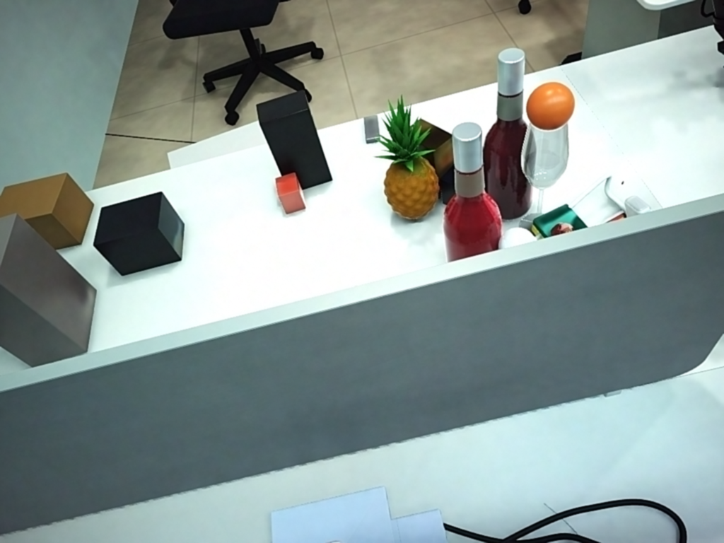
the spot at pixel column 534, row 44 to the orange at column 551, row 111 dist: 206.1 cm.
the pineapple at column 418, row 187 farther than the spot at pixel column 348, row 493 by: 17.6 cm.
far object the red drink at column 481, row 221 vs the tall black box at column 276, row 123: The tall black box.
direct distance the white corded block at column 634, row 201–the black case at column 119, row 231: 84.4 cm.
